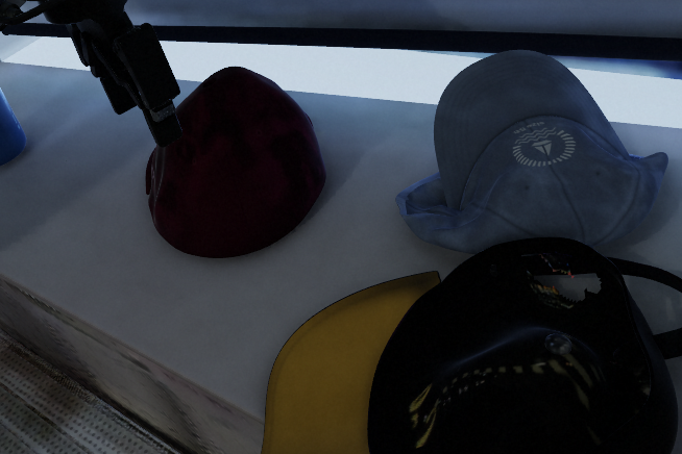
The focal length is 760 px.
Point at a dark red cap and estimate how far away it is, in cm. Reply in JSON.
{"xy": [248, 158], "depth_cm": 64.1}
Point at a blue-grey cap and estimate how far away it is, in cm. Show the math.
Location: (511, 155)
Opposite edges: (433, 125), (644, 218)
Apparent size = √((644 - 433)² + (218 - 125)²) = 231 px
True size ≈ 18.9 cm
Depth = focal length · true size / apparent size = 760 · 18.9 / 231 = 62.2 cm
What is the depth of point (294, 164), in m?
0.669
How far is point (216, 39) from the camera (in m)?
0.962
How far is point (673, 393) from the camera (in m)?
0.413
